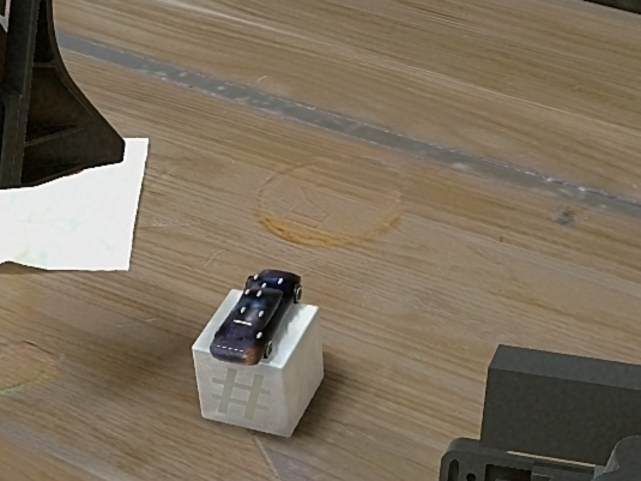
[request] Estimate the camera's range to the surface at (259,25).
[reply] 1124 mm.
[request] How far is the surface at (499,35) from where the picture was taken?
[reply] 1095 mm.
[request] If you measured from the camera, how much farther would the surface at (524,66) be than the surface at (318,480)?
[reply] 339 mm.
